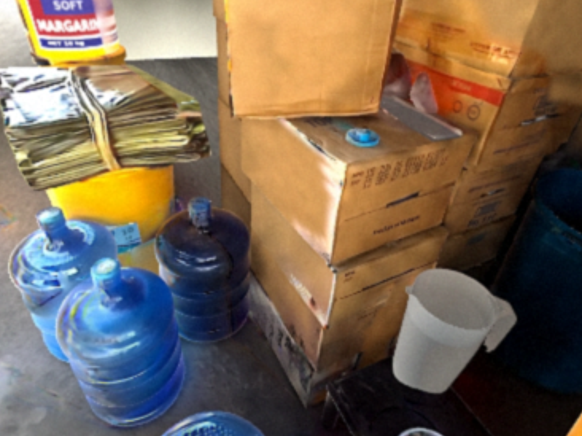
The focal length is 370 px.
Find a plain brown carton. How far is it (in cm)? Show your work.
Pixel: (317, 53)
Endpoints: (224, 17), (397, 27)
Size in the image = sqrt((397 - 224)**2 + (27 - 17)**2) = 173 px
True size ~ 30.1 cm
Depth = focal length * true size / size in the image = 370 * 30.1 / 173 = 64.4 cm
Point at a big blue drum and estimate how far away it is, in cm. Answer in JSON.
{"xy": [560, 264], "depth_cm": 93.2}
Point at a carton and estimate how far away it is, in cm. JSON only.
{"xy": [399, 261], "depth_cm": 80.1}
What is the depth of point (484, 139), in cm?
72.2
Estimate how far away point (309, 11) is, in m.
0.63
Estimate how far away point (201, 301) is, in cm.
107.1
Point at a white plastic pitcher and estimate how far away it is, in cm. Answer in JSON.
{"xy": [431, 334], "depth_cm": 76.5}
